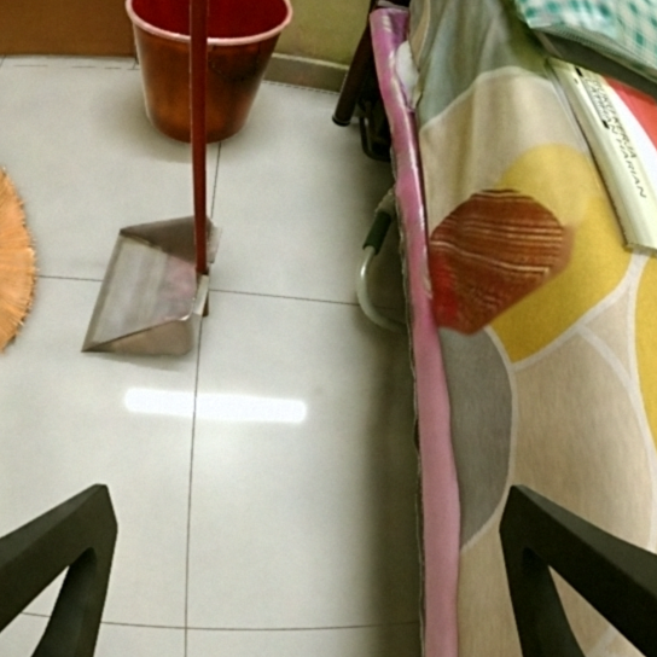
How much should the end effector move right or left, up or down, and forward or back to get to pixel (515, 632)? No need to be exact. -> Right 20 cm, down 34 cm, forward 19 cm.
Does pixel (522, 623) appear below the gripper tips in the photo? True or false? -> True.
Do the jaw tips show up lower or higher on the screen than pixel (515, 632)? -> Higher.
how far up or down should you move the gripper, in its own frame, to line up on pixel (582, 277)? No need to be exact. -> Down 5 cm.
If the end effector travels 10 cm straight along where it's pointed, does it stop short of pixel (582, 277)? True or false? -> True.
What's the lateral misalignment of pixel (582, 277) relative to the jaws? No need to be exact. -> Right 25 cm.
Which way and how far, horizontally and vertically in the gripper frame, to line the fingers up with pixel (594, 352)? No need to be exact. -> Right 24 cm, down 10 cm.
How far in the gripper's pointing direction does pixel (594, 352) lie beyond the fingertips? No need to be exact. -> ~28 cm.
